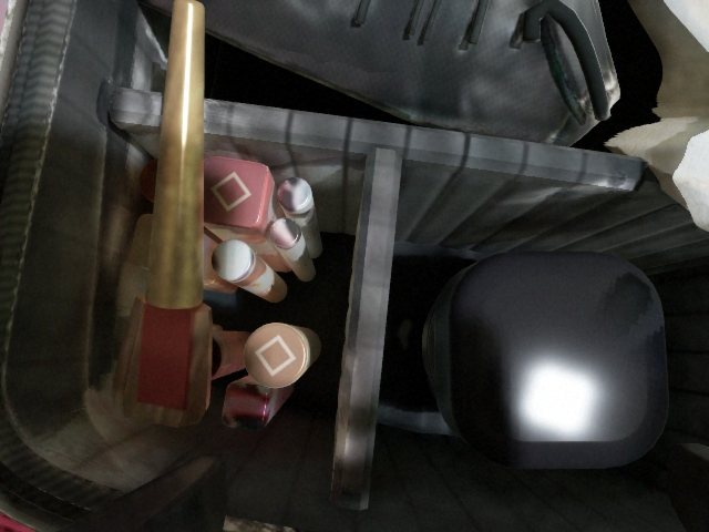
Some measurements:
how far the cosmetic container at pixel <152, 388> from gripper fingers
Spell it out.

Eighty-five millimetres.

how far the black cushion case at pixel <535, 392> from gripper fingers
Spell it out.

Eighty-five millimetres.

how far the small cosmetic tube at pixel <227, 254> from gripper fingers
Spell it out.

Ninety-one millimetres.

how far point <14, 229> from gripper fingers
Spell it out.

One hundred three millimetres.

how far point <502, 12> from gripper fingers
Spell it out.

One hundred seven millimetres.

